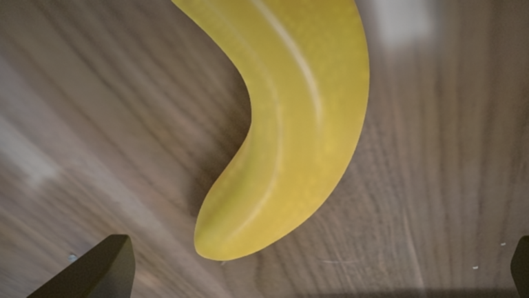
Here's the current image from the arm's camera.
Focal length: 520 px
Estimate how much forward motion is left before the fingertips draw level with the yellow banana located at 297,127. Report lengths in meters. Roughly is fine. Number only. 0.04
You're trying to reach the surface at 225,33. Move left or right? left
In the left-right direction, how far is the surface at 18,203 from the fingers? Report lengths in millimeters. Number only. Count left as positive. +117
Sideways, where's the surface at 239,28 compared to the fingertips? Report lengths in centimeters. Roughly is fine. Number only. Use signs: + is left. +2
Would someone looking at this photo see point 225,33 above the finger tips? yes
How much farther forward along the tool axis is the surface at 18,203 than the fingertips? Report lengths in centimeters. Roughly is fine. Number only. 9
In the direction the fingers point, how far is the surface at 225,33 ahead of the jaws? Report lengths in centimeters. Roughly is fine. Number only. 3
